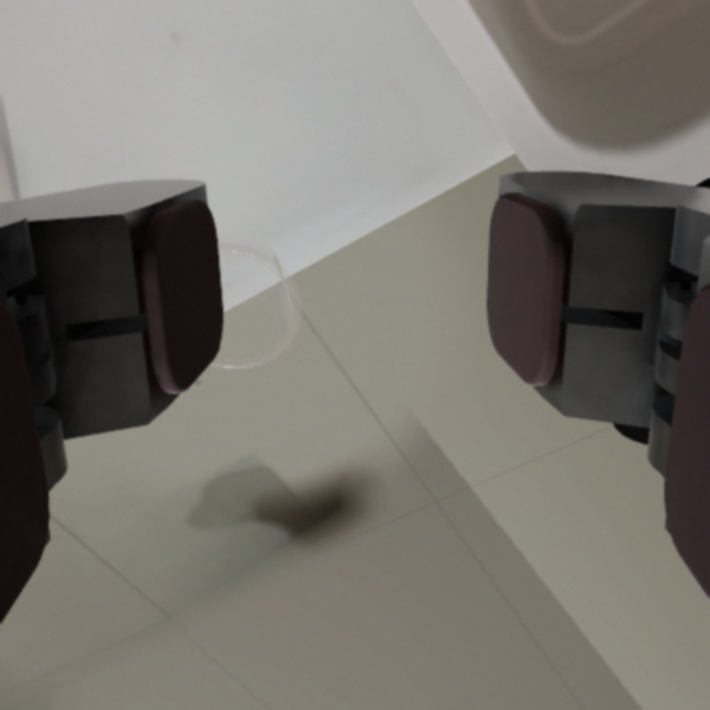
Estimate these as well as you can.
Seen from the camera, pixel column 634, row 300 lies at a depth of 10.7 centimetres.
The range from the camera to pixel column 695, row 237 is 9.0 centimetres.
Pixel column 97, row 200 sits 12.1 centimetres from the camera.
Pixel column 639, row 190 is at a depth of 11.8 centimetres.
Seen from the camera, pixel column 81, row 351 lies at a depth of 11.0 centimetres.
Of pixel column 39, row 340 and pixel column 470, row 68, the shallower in depth is pixel column 39, row 340.
Between pixel column 81, row 351 and pixel column 634, row 300, the distance is 8.1 centimetres.
